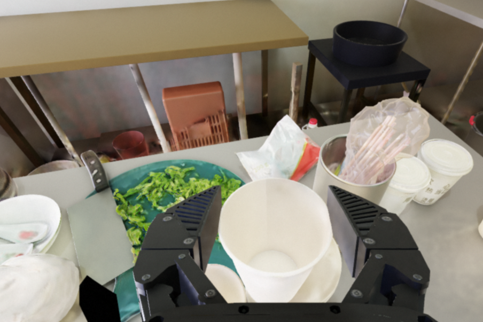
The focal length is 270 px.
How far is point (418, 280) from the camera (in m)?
0.104
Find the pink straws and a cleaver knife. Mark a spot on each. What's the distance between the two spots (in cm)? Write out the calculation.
Pink straws: at (376, 141), depth ~ 32.7 cm
Cleaver knife: at (92, 245), depth ~ 43.4 cm
Difference in the image plane ~ 43.6 cm
Depth difference = 43.4 - 32.7 = 10.7 cm
Total distance = sqrt(difference in the image plane**2 + depth difference**2) = sqrt(43.6**2 + 10.7**2) = 44.9 cm
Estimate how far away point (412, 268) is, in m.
0.111
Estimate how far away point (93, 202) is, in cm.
49.4
